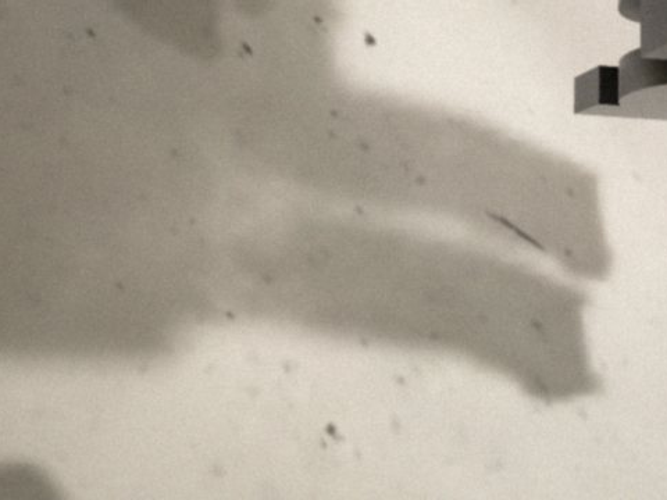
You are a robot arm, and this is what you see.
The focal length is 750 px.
the surface at (x=114, y=265) distance from the surface at (x=553, y=222)	12.4cm
the surface at (x=114, y=265) distance from viewpoint	17.6cm
the surface at (x=553, y=222) distance to camera	21.9cm
depth of the surface at (x=306, y=161)	19.9cm
